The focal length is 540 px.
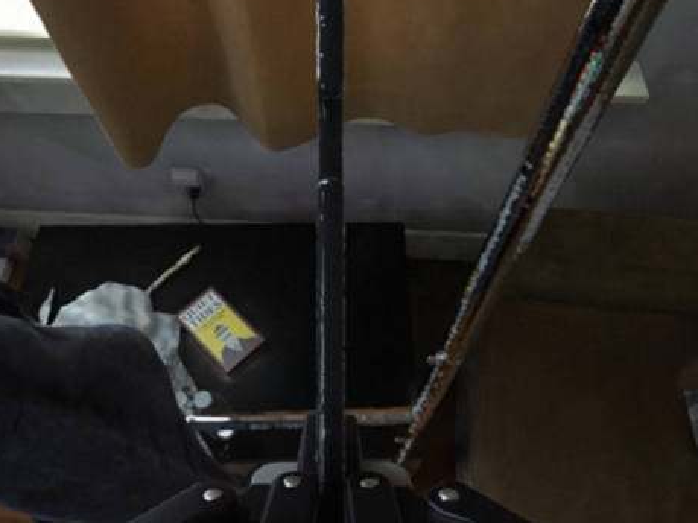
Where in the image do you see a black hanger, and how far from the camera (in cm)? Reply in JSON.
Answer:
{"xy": [333, 294], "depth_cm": 13.1}

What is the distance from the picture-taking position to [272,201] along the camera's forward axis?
5.216ft

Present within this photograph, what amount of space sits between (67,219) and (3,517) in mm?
872

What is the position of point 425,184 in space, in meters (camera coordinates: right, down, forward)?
(0.207, -0.210, 1.485)

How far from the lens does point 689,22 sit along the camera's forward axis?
40.46 inches

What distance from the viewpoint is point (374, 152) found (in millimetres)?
1383

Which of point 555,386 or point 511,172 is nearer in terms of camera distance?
point 555,386

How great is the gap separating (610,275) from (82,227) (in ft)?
4.02

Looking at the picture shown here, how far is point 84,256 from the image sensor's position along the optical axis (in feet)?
4.16

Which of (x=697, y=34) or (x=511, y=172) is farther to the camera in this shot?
(x=511, y=172)

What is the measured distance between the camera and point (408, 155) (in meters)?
1.39

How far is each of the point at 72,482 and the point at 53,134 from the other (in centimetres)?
139.1

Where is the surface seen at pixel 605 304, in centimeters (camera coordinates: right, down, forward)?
(58.5, 9.9, 124.5)

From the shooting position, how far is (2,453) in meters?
0.19

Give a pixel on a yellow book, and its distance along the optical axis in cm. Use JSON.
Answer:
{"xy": [210, 315], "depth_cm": 117.2}

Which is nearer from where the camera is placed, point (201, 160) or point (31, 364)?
point (31, 364)

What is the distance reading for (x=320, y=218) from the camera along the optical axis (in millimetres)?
133

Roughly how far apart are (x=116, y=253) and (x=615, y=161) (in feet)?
4.09

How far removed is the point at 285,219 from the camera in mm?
1670

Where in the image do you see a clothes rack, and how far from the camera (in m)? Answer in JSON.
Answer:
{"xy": [624, 14], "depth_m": 0.178}
